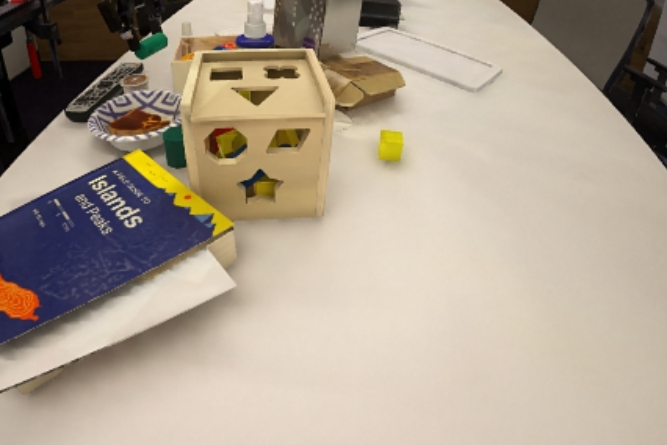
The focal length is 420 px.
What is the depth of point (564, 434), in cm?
24.7
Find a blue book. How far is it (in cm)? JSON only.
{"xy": [121, 210], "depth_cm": 38.6}
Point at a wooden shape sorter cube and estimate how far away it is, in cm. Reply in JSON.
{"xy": [299, 201], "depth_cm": 44.0}
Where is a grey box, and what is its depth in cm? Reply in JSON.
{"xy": [328, 10], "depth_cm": 62.9}
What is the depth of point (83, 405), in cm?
27.2
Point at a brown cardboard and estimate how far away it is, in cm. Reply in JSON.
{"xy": [353, 91], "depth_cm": 61.3}
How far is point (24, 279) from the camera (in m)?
0.301
